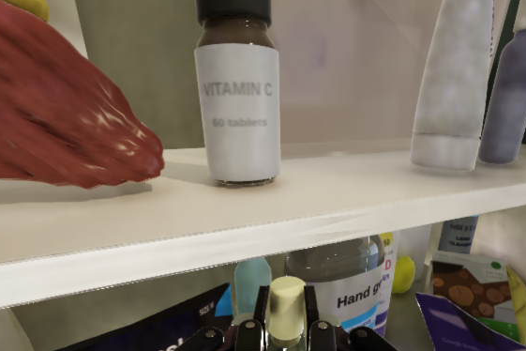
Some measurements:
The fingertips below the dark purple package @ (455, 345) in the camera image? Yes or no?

no

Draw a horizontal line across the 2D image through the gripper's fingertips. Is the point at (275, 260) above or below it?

above

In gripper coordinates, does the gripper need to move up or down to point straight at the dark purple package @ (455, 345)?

down

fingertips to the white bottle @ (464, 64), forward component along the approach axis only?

0.024 metres

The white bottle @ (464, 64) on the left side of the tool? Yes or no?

no

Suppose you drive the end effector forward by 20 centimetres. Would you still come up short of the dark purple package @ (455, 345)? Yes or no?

no

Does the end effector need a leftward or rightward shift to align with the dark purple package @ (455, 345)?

right

